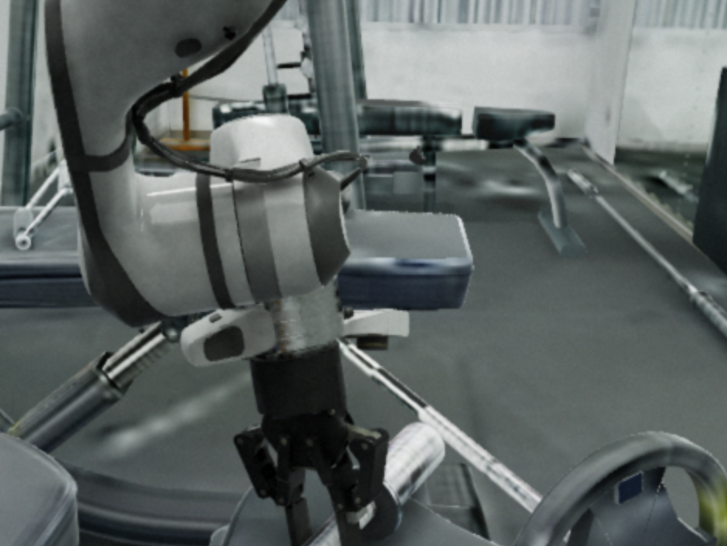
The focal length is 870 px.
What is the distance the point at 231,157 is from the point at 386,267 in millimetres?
657

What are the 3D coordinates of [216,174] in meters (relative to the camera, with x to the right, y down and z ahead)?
(-0.094, -0.063, 0.551)

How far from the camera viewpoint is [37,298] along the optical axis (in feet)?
4.22

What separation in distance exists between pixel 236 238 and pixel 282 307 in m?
0.11

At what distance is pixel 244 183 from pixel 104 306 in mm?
123

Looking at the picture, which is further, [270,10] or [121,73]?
[121,73]

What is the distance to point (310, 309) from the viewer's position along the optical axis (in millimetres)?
659

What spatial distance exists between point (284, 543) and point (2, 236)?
84.8 centimetres

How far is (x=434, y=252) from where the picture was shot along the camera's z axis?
131.0 cm

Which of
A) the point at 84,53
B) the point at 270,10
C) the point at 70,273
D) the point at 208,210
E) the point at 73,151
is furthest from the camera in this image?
the point at 70,273

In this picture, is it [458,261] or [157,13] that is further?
[458,261]

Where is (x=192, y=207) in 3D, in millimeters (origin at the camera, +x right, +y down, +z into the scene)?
(-110, -42, 555)

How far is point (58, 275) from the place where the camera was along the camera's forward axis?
1274 millimetres

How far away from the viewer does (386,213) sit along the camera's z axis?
1529 mm

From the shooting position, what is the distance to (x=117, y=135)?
0.48 metres

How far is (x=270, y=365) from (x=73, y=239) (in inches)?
31.90

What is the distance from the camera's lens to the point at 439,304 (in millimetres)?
1304

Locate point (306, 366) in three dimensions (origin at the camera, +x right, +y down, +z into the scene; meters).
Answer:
(-0.044, 0.072, 0.670)

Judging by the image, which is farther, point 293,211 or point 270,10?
point 293,211

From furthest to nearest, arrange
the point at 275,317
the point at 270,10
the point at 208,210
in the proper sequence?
the point at 275,317 > the point at 208,210 > the point at 270,10

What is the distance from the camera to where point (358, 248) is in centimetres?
132.8

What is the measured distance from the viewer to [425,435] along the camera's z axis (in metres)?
0.88

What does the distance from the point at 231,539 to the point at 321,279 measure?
334 millimetres
